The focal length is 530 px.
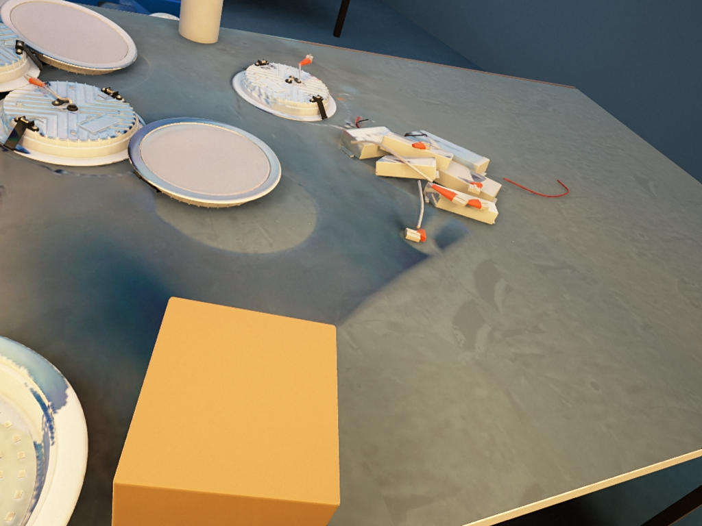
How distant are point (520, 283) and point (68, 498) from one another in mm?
557

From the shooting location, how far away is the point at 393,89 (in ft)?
3.521

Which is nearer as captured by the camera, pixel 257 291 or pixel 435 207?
pixel 257 291

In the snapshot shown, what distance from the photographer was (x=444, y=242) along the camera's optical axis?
0.713m

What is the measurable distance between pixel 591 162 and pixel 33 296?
103.0 cm

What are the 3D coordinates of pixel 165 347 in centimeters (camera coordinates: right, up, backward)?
(-10.5, -4.8, -30.2)

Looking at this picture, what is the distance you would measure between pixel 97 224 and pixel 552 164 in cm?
82.2

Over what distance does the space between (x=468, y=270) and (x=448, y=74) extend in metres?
0.732

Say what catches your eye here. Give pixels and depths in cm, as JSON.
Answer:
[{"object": "white disc", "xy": [270, 97], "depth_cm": 83.8}]

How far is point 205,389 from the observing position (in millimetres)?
290

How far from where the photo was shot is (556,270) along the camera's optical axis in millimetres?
743

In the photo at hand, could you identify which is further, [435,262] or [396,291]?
[435,262]

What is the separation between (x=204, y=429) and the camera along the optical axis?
0.273m

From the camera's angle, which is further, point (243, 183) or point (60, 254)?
point (243, 183)

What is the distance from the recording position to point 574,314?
0.679 m

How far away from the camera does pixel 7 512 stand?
12.49 inches

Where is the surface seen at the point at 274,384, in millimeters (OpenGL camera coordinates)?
(-44, -70, -306)

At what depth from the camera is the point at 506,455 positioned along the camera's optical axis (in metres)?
0.482
